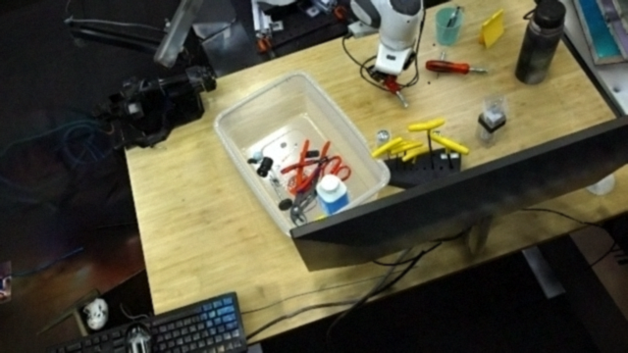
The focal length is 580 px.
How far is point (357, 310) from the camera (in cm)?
209.7
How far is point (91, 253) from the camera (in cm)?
233.4
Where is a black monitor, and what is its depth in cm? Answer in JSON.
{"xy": [498, 180], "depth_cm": 91.8}
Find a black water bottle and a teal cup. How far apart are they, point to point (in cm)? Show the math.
Black water bottle: pixel (536, 71), depth ≈ 146.8 cm
Teal cup: pixel (440, 18), depth ≈ 159.5 cm
Gap across the image ≈ 27.2 cm
Depth gap = 159.5 − 146.8 = 12.7 cm
Straight-line distance = √(gap across the image² + depth gap²) = √(27.2² + 12.7²) = 30.0 cm
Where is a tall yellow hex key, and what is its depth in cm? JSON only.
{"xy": [434, 124], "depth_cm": 123.8}
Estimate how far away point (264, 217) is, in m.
1.44
